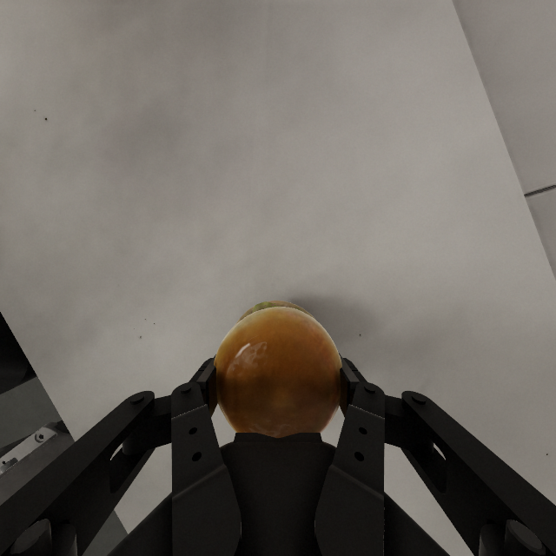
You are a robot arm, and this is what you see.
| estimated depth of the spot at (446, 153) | 18 cm |
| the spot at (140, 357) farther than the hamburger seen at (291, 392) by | 11 cm |
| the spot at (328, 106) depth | 18 cm |
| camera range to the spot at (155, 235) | 19 cm |
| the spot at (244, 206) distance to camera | 19 cm |
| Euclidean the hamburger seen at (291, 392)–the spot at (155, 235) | 21 cm |
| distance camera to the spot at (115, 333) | 20 cm |
